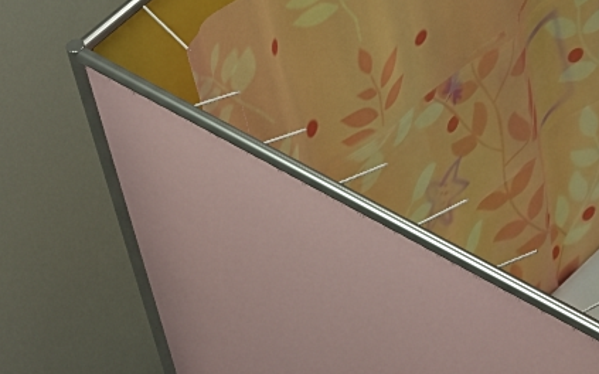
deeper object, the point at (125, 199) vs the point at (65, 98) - The point at (65, 98).
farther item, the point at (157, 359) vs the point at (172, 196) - The point at (157, 359).
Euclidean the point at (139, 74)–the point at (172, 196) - 0.15 m.
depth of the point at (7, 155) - 4.17 m.
